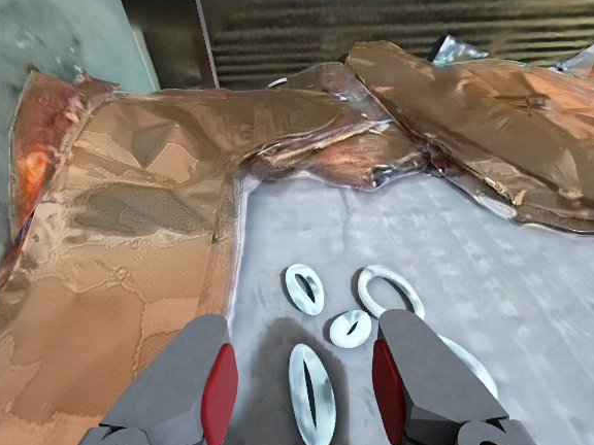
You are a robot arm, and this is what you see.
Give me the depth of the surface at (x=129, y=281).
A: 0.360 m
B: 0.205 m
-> B
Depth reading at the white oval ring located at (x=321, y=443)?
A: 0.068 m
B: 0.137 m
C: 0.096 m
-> B
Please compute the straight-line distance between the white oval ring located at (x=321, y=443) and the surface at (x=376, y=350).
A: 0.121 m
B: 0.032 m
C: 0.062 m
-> C
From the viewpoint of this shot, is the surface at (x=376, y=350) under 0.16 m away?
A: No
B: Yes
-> B
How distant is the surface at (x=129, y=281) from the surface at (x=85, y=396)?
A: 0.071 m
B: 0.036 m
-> A
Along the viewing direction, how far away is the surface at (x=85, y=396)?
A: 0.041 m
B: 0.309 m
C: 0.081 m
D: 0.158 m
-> D
